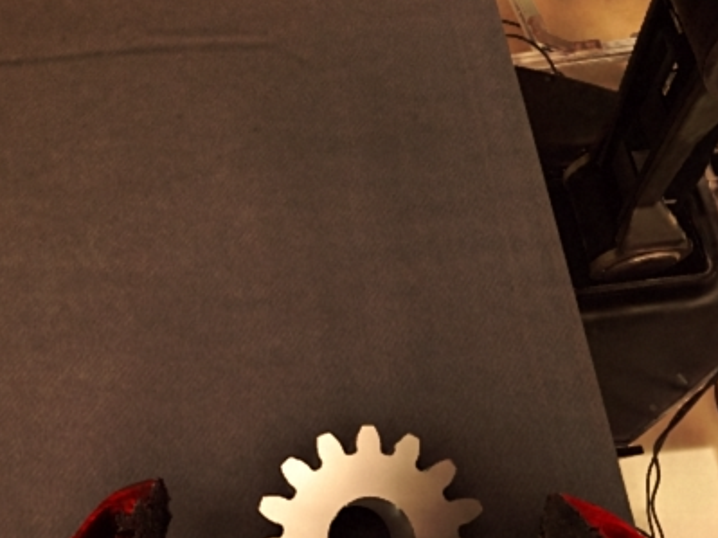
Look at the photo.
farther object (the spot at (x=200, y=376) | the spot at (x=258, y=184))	The spot at (x=258, y=184).
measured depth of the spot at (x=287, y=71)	17.4 centimeters.
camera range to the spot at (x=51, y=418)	12.1 centimeters.
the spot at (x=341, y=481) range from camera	9.8 centimeters.
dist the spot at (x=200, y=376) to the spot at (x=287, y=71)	9.4 centimeters.
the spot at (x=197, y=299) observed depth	13.9 centimeters.
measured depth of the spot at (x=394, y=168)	16.3 centimeters.
